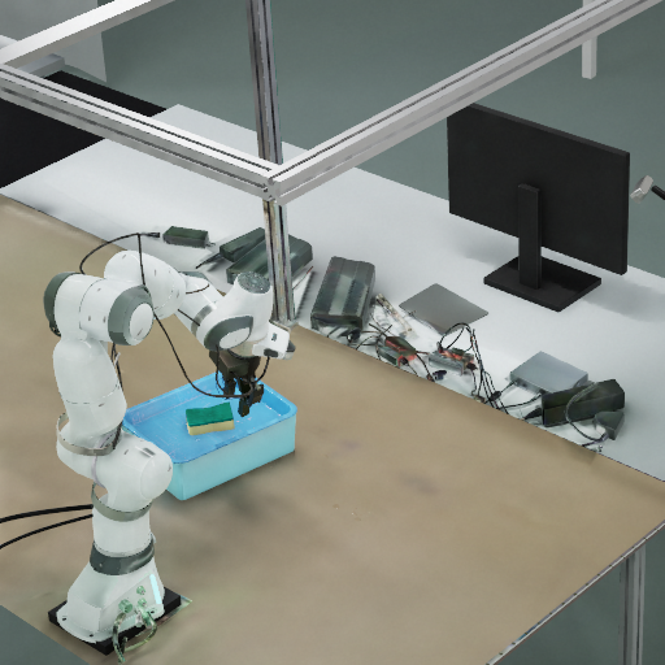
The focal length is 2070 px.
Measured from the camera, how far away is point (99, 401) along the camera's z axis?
12.539 feet

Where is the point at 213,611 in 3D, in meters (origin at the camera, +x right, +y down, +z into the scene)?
(-0.237, 0.556, 4.131)

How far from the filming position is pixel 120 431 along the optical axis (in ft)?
12.888

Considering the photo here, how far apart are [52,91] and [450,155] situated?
6.560 ft

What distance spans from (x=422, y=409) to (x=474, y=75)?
1539mm

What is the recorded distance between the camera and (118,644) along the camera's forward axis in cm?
404.4

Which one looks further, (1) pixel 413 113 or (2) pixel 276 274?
(2) pixel 276 274

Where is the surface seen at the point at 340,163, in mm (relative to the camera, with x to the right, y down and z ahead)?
(13, -255, 3113)

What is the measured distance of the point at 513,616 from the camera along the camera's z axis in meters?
4.069

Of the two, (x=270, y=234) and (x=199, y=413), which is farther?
(x=270, y=234)

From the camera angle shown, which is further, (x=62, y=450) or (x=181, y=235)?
(x=181, y=235)

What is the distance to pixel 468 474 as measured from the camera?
449.1cm

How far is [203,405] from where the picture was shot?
182.42 inches

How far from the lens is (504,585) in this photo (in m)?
4.154

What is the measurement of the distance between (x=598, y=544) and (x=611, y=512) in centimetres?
11.7

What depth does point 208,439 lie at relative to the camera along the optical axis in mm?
4512

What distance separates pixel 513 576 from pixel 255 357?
2.269ft
